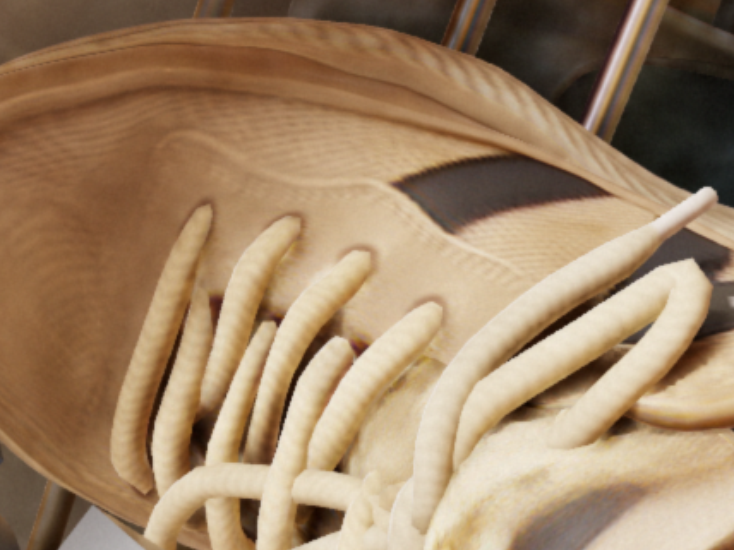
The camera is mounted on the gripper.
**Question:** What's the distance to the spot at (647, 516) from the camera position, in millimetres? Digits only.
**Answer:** 155

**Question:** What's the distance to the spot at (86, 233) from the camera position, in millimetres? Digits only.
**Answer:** 239

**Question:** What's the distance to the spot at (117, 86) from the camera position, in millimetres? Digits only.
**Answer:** 242

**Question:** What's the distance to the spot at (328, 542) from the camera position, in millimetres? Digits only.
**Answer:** 192

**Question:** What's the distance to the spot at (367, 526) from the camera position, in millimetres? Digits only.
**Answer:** 188

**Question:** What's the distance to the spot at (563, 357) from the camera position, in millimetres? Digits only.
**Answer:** 172

